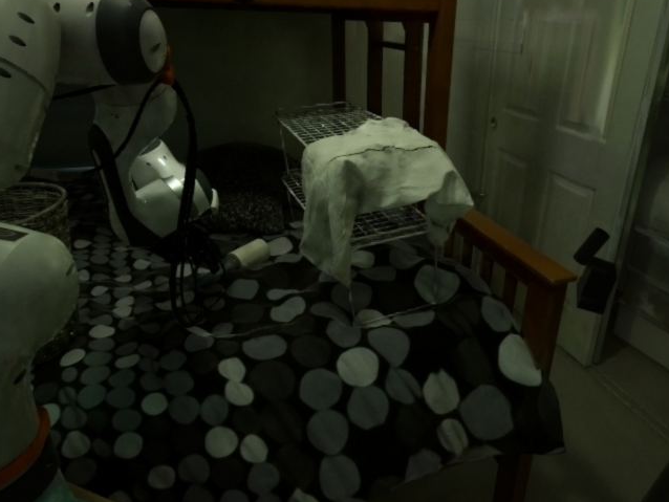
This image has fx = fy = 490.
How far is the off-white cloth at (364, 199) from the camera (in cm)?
100.7
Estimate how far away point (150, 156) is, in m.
0.90
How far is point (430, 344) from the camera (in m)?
1.03
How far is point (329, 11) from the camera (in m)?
2.09
